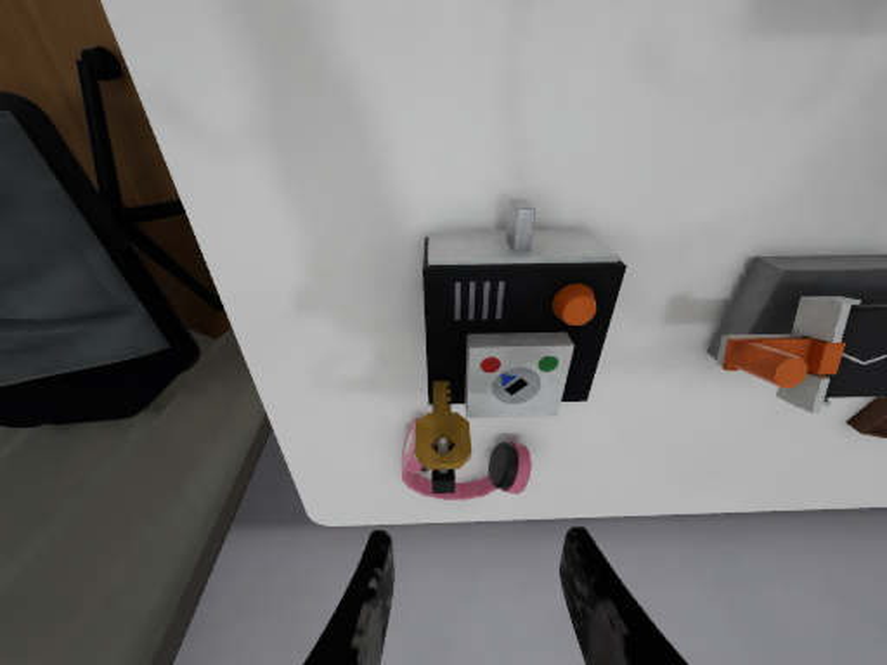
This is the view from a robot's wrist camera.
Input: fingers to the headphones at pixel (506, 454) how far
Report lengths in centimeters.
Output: 21.4 cm
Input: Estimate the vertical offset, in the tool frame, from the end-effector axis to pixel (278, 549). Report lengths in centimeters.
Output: down by 30.7 cm
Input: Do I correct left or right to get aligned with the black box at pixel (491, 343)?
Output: right
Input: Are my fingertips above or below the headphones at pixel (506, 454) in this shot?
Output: below
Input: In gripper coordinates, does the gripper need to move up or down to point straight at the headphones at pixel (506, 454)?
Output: down
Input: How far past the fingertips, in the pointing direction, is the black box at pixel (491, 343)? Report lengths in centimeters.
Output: 10.7 cm
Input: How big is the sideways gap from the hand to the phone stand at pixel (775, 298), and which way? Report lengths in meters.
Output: right by 0.211 m
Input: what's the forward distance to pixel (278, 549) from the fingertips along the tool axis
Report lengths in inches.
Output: 8.9 in
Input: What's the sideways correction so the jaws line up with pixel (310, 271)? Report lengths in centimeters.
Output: left by 10.4 cm
